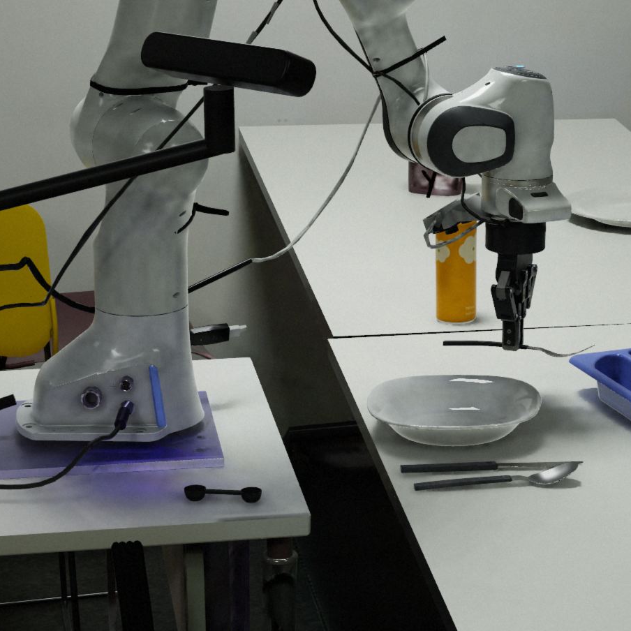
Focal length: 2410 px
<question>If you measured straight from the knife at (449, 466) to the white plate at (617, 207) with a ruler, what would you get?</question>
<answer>A string stretched from the knife at (449, 466) to the white plate at (617, 207) would measure 1.33 meters.</answer>
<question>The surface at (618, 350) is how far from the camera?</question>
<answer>Looking through the camera, the surface at (618, 350) is about 3.11 meters away.</answer>
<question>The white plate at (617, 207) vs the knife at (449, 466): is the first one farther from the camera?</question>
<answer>yes</answer>
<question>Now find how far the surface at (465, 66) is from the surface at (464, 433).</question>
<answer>From the surface at (464, 433) to the surface at (465, 66) it is 2.06 meters.</answer>
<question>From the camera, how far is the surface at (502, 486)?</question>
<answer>From the lens, the surface at (502, 486) is about 2.76 meters away.</answer>
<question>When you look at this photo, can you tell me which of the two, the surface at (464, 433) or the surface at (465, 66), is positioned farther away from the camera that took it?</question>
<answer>Of the surface at (464, 433) and the surface at (465, 66), the one farther from the camera is the surface at (465, 66).</answer>
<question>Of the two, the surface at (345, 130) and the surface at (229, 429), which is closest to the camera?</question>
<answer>Of the surface at (345, 130) and the surface at (229, 429), the camera is closer to the surface at (229, 429).</answer>
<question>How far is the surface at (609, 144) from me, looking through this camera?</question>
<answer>From where the picture was taken, the surface at (609, 144) is about 4.54 meters away.</answer>
